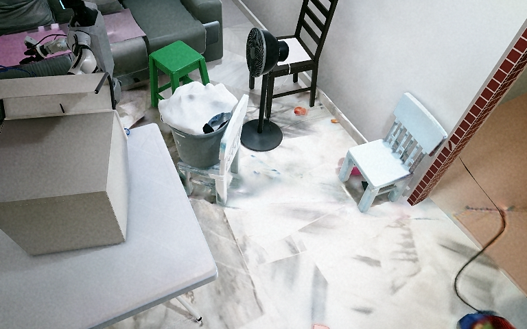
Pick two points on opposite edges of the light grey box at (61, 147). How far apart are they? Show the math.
Actual span ≈ 57.5 cm
Edge pixels: (57, 76), (67, 250)
Span in the image = √((67 - 57)² + (250 - 76)²) = 174 px
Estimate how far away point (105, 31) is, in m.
1.704
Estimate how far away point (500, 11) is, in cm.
151.7
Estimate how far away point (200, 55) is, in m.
2.472
